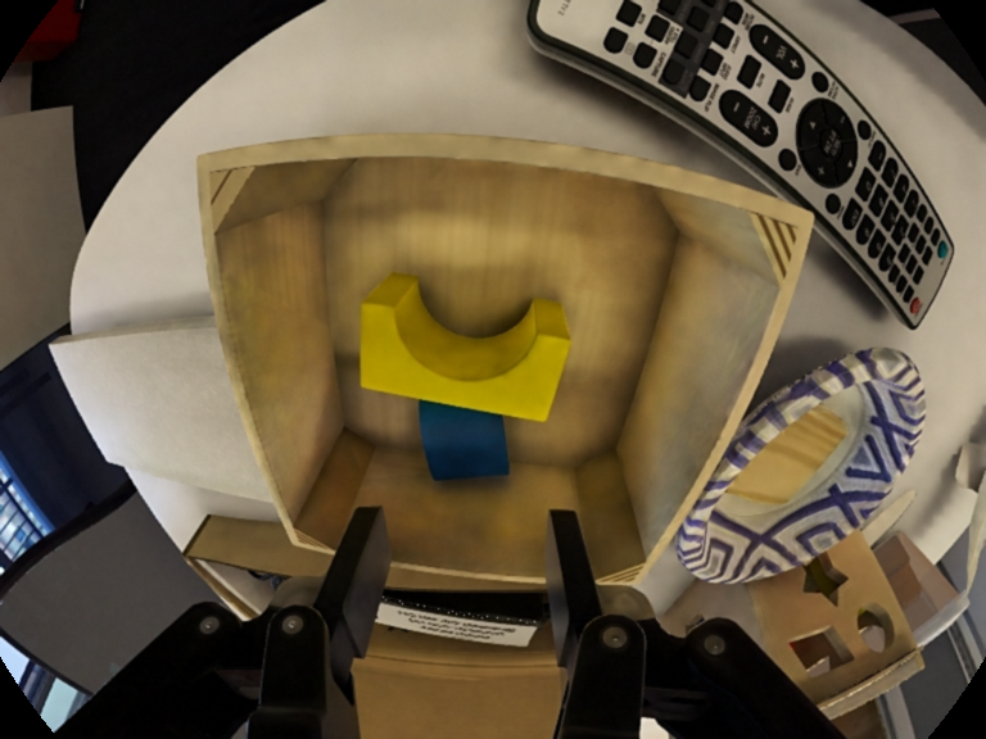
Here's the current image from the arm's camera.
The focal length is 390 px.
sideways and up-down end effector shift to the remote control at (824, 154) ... right: 11.2 centimetres, then up: 11.5 centimetres
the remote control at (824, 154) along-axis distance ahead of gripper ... 1.2 centimetres
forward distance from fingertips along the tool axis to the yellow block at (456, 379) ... 2.5 centimetres
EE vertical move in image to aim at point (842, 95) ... up
